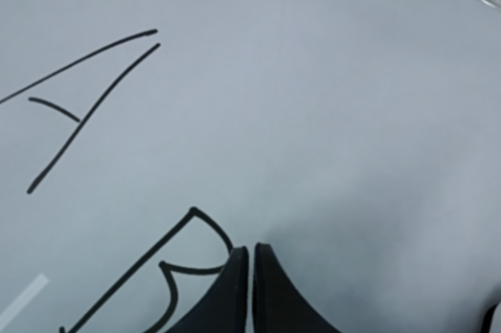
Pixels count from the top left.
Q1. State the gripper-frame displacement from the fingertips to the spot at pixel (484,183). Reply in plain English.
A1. 12.1 cm to the right, 1.1 cm up and 6.1 cm forward to get there.

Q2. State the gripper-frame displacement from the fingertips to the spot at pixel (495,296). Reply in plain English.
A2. 11.4 cm to the right, 3.1 cm down and 2.1 cm forward to get there.

